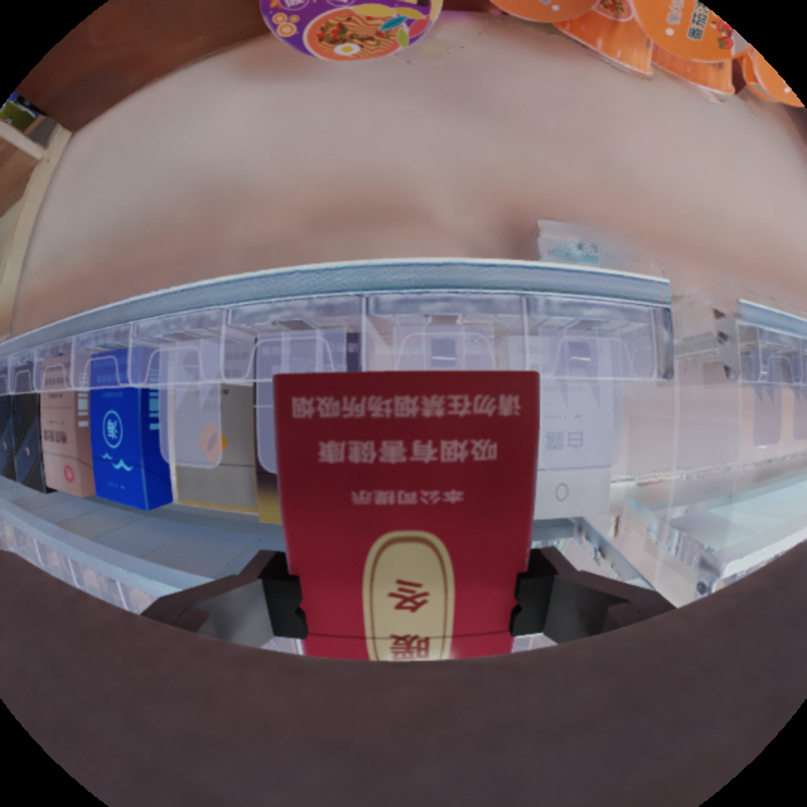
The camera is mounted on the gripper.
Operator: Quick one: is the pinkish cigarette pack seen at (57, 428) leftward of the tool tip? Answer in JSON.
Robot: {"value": true}
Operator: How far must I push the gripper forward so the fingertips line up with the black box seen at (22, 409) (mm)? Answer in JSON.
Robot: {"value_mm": 62}
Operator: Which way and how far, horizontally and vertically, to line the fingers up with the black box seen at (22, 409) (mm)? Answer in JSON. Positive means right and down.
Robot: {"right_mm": -292, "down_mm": -39}
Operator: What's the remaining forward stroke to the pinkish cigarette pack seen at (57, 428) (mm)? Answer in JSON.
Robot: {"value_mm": 57}
